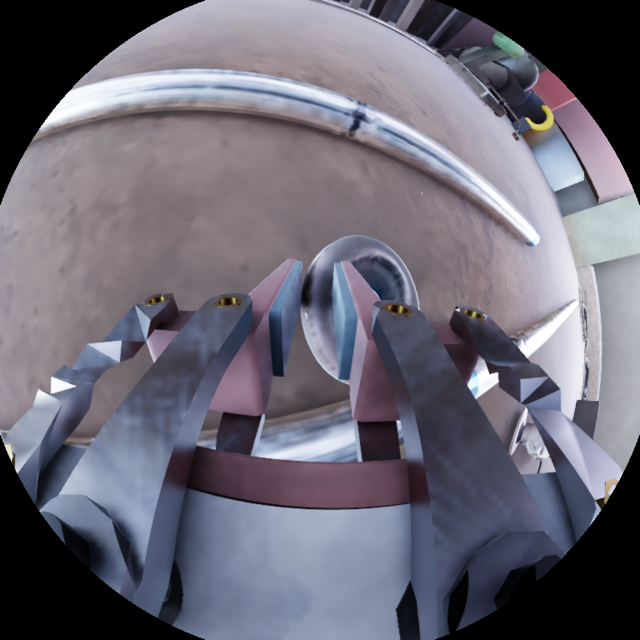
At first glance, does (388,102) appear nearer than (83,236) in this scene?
No

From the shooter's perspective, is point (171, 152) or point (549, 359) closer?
point (171, 152)

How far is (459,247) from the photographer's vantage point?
24.5 cm

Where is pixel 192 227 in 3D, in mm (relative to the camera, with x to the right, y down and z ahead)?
(-87, -63, 136)

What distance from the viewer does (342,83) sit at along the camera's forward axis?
21.4 centimetres

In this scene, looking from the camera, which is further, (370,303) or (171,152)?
(171,152)

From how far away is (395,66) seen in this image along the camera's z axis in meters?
0.305

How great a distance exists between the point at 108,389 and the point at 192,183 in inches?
6.19

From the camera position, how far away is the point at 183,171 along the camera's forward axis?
13.4 cm

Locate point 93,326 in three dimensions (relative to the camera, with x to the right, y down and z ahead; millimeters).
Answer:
(-150, 4, 104)

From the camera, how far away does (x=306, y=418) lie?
12.4 cm

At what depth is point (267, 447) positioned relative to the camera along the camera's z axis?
104 millimetres

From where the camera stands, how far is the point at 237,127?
6.02 inches

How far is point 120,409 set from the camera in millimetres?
17

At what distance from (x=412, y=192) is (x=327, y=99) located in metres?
0.137

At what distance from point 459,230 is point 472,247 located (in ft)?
0.102

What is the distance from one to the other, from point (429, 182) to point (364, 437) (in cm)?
30.7
